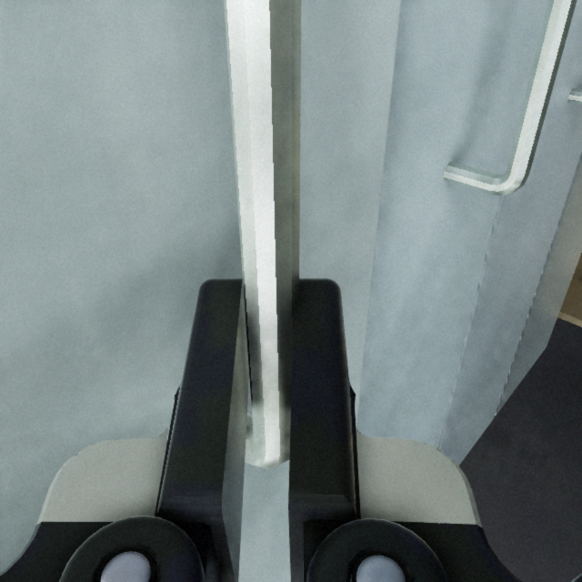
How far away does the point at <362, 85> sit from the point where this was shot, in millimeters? Maybe 116 mm.
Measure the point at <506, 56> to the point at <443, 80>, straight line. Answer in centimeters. 5.2 cm or so.
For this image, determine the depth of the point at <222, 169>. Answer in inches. 3.7 in.
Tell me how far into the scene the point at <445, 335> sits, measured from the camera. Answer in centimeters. It's roughly 29.1 cm from the lens.
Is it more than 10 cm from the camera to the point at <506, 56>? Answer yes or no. yes
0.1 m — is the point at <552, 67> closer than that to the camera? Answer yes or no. no
